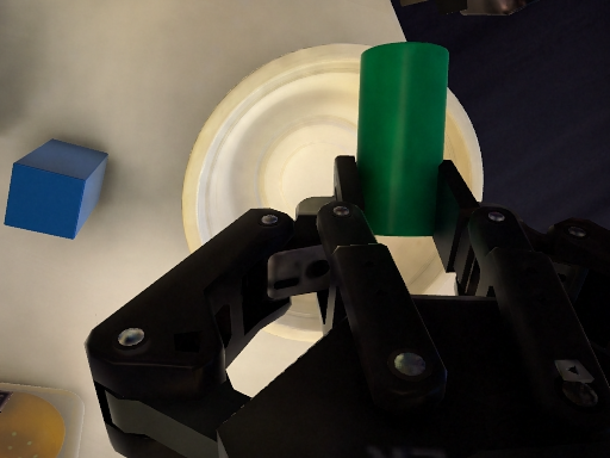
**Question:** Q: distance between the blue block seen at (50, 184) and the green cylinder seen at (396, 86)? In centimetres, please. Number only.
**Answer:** 15.6

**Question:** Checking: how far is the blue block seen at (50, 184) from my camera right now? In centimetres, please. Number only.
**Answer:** 21.7

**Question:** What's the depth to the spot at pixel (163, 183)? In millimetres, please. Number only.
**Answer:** 286

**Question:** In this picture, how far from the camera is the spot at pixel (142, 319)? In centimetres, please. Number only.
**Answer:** 8.9

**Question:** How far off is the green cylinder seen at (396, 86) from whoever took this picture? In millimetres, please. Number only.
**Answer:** 153

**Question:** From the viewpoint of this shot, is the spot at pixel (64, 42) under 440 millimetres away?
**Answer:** Yep.

